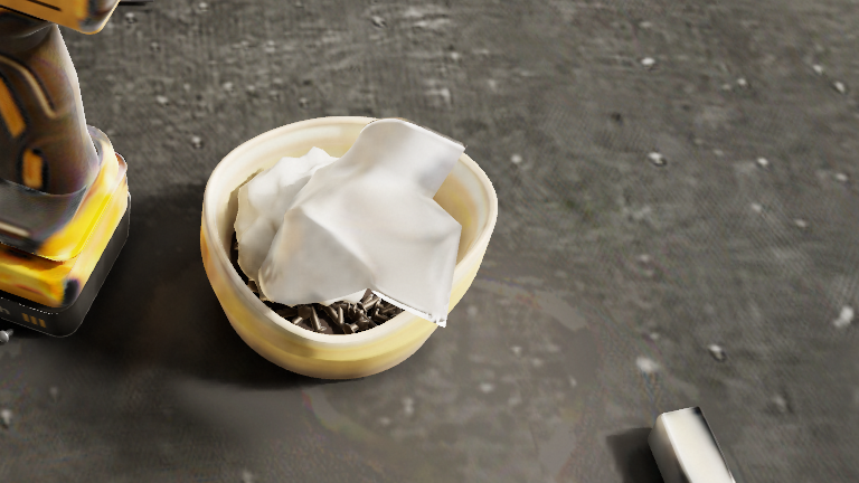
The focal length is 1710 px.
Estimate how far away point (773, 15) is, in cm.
86.9
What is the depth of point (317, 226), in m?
0.607
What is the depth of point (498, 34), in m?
0.831
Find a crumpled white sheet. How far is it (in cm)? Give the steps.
Position in the image: (381, 187)
Endpoints: (338, 300), (360, 132)
Apparent size = sqrt((360 - 338)**2 + (300 - 132)**2) = 169 px
True size ~ 6.3 cm
Depth = focal length * true size / apparent size = 1710 * 6.3 / 169 = 63.7 cm
